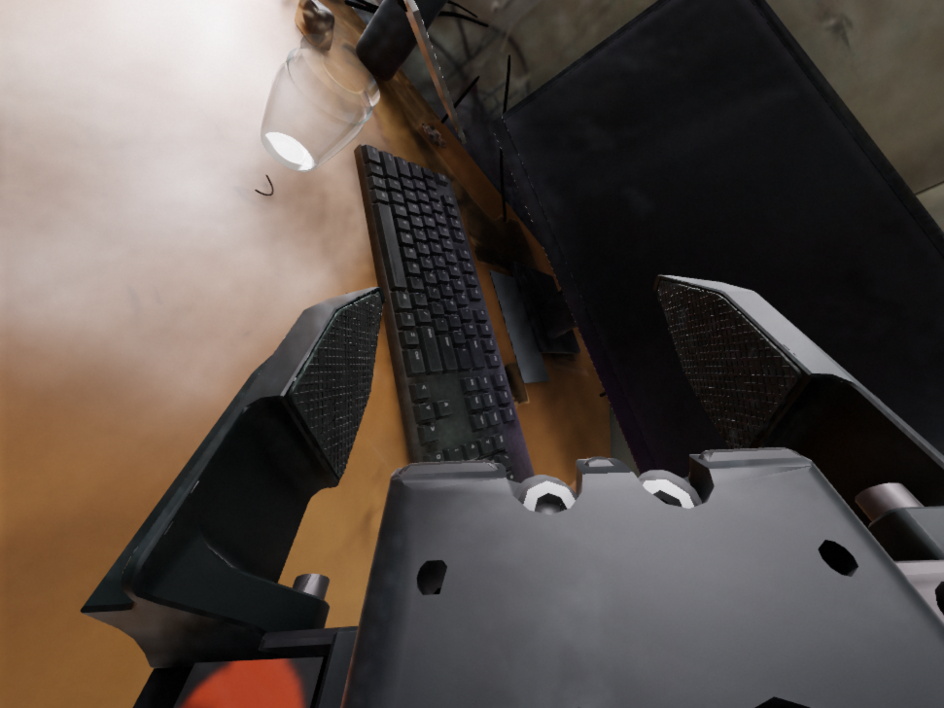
[request] Which direction, left or right, aligns the end effector with the black keyboard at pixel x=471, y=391?
[reply] left
[request] Side of the spot at pixel x=870, y=382 with respect to the end effector: left or right?
[reply] right
[request] Is the spot at pixel x=641, y=114 less than 6.9 in away from the gripper tips or not? True or false?
[reply] False.
[request] quick check: the clear container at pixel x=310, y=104 left or right of the tool tip
[reply] left
[request] The spot at pixel x=639, y=381 right of the gripper? True or false?
[reply] True.
